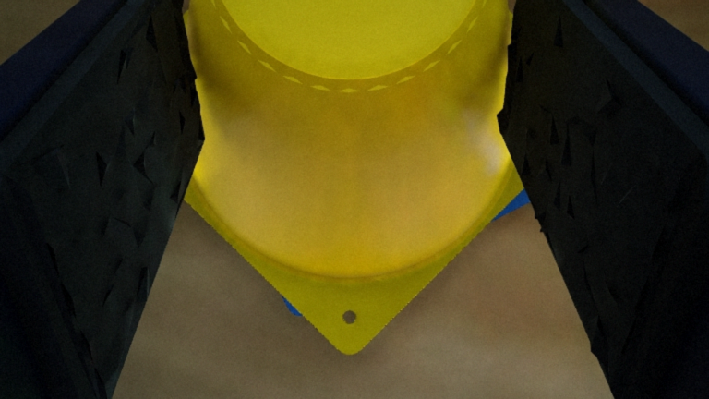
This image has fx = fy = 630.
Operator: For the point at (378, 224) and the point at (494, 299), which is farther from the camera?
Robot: point at (494, 299)
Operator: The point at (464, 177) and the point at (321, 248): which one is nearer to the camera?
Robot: point at (464, 177)
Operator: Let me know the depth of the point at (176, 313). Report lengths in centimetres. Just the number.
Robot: 27.2
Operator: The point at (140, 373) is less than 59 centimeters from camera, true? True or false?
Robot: True
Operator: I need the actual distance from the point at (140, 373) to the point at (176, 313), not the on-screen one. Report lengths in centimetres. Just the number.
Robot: 3.1
